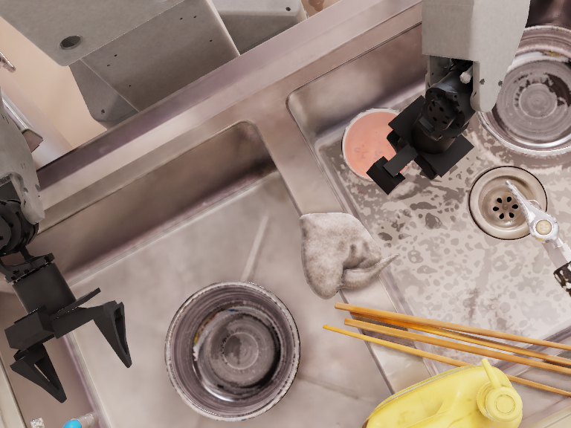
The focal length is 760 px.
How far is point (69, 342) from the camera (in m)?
1.232
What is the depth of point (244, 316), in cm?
118.2
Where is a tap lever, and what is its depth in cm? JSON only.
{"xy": [546, 224], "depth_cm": 72.4}
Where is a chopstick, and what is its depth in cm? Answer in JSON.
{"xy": [419, 320], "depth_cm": 90.8}
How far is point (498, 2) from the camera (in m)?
0.847
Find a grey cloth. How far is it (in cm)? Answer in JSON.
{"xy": [327, 249], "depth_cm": 93.4}
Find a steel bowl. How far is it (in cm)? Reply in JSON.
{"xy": [233, 365], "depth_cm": 116.9}
